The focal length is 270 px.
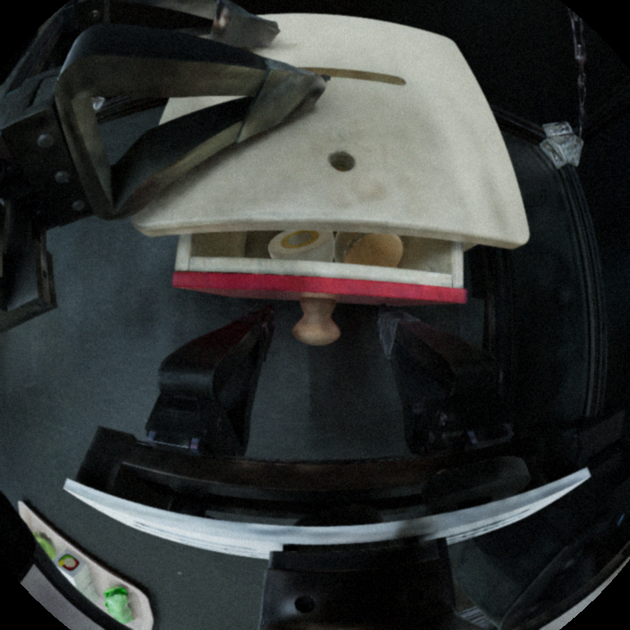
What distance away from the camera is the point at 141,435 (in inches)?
6.82

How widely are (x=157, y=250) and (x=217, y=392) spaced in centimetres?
16.0

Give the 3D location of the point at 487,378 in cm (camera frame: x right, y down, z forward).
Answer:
(5.5, 2.0, 7.4)

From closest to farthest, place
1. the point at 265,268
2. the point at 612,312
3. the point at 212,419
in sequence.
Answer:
the point at 212,419 < the point at 265,268 < the point at 612,312

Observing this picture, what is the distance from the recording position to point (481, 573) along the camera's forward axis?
0.108 meters

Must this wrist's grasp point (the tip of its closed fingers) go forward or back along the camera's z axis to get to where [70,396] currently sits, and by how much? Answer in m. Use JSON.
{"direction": "forward", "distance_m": 0.022}

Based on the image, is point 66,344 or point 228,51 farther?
point 66,344

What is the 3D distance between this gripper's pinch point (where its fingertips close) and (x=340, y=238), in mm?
42

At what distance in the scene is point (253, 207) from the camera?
0.254ft

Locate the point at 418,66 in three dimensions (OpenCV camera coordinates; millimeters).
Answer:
(50, -120, 88)

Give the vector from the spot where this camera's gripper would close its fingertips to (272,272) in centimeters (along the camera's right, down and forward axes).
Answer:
(-2.1, -1.2, -5.3)

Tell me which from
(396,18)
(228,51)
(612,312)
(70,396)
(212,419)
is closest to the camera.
(228,51)

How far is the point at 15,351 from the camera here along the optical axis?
0.557 ft

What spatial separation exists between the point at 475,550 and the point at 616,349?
0.962ft

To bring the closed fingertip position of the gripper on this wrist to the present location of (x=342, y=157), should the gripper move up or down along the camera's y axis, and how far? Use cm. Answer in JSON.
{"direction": "up", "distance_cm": 5.2}

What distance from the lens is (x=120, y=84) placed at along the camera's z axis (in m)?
0.028

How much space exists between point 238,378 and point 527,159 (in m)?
0.359

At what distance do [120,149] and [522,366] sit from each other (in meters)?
0.433

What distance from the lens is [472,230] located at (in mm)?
80

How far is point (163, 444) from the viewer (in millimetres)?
61

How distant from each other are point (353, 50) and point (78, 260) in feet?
0.866

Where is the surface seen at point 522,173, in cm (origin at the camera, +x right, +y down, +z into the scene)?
(22.4, -15.3, 21.0)

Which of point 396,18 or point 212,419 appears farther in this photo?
point 396,18

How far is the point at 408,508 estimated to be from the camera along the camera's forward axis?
7.1cm

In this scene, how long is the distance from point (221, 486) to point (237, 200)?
0.265 ft

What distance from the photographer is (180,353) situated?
3.23 inches

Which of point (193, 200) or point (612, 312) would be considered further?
point (612, 312)
